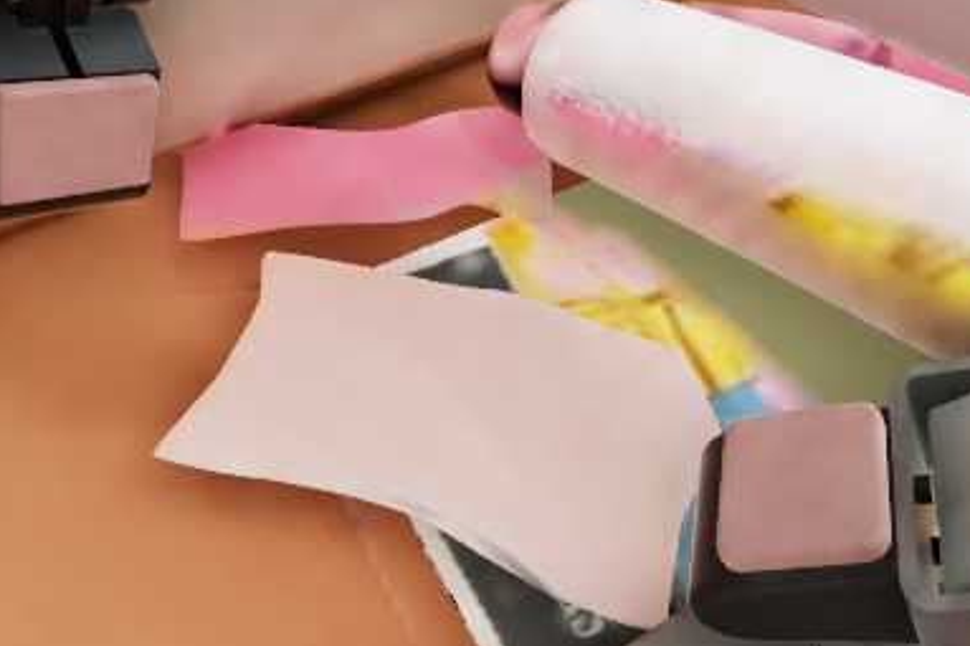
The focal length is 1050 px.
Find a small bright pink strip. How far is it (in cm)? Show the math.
Position in the image: (485, 163)
Endpoints: (184, 180), (549, 164)
Apparent size = √((549 − 184)² + (180 − 164)²) = 365 px
Actual size ≈ 7.1 cm
Distance = focal length × actual size ÷ apparent size = 1050 × 7.1 ÷ 365 = 20.4 cm
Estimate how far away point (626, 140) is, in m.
0.169
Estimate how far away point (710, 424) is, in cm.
17.1
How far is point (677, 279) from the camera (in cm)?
19.0
